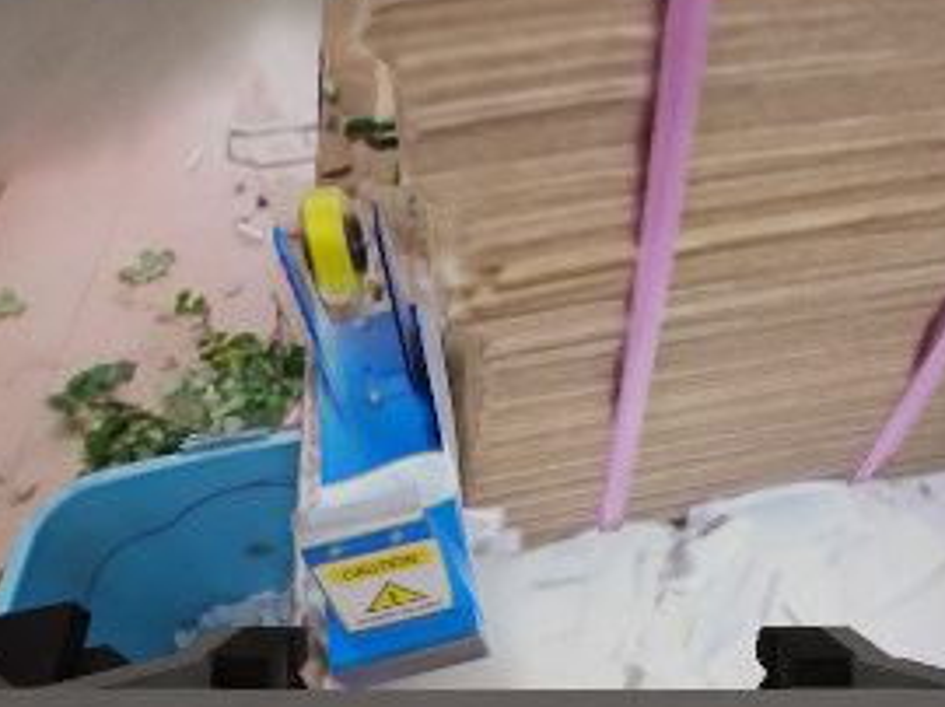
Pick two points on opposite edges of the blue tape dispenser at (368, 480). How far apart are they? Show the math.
Physical size ≈ 20.0 cm
Endpoints: (305, 192), (412, 675)
Size in the image = sqrt((412 - 305)^2 + (675 - 192)^2) = 495 px
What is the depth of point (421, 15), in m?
0.153
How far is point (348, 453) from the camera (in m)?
0.320
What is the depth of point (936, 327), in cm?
26.9
